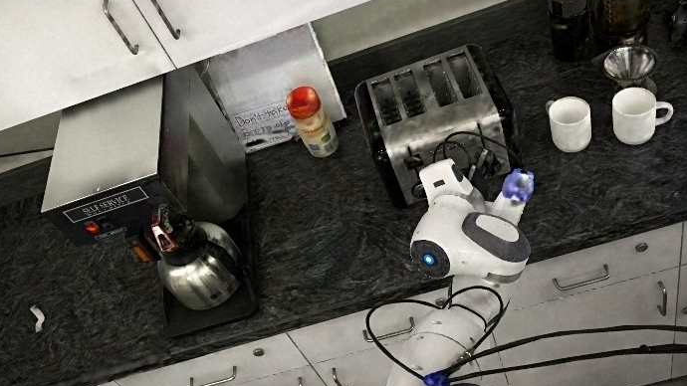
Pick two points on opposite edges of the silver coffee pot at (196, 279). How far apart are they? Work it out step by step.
True span ≈ 16.2 cm
Opposite edges: (165, 286), (230, 237)
Span in pixels = √((230 − 165)² + (286 − 237)²) = 81 px
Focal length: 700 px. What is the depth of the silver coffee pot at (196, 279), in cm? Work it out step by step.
Depth = focal length × true span / span in pixels = 700 × 16.2 / 81 = 140.0 cm
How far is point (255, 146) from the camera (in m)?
1.73
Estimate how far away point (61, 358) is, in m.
1.51
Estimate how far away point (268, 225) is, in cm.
156.8
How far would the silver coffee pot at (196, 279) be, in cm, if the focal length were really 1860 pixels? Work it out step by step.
Depth = focal length × true span / span in pixels = 1860 × 16.2 / 81 = 372.0 cm
